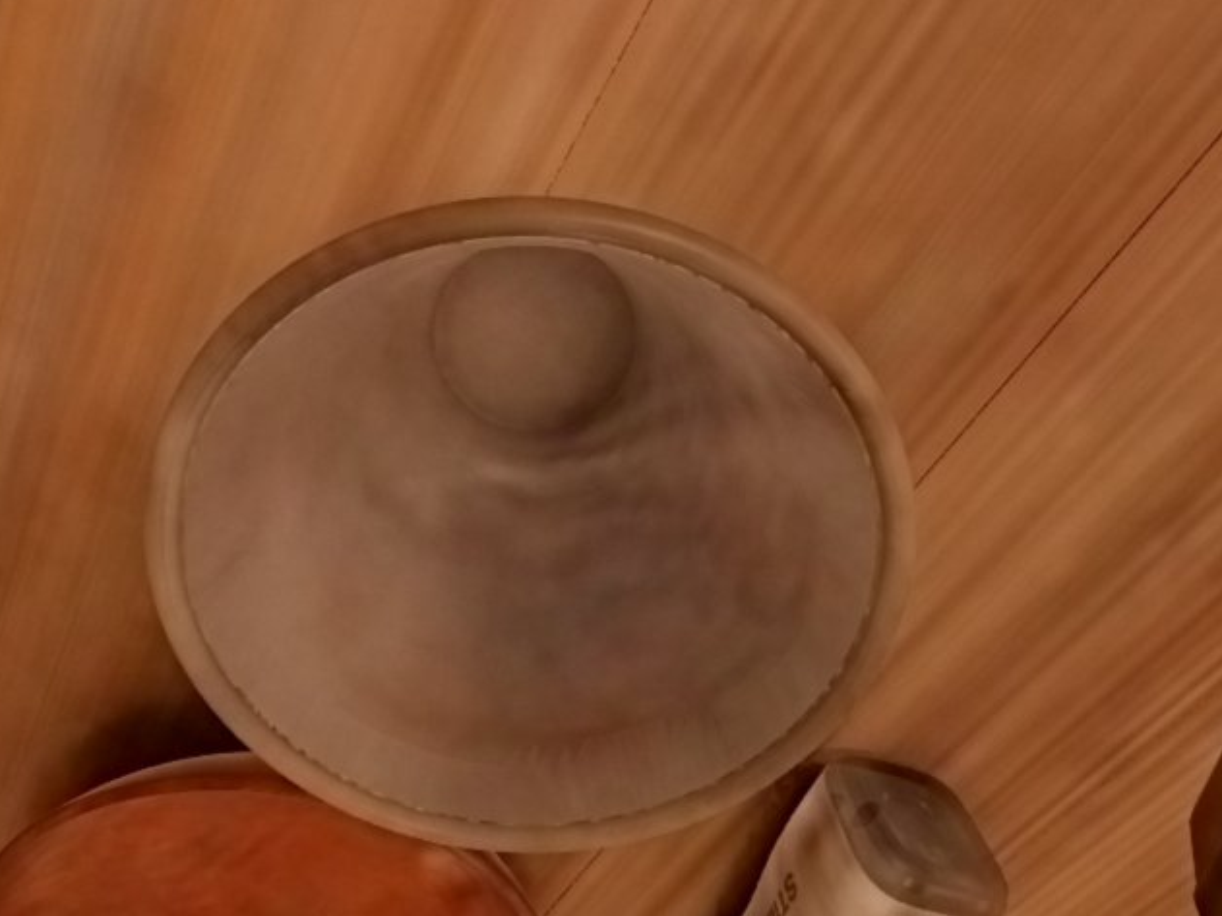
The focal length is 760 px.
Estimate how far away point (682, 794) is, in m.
0.126
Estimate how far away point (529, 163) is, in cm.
20.2
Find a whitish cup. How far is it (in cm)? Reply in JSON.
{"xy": [440, 461], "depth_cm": 19.7}
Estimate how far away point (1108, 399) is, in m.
0.231
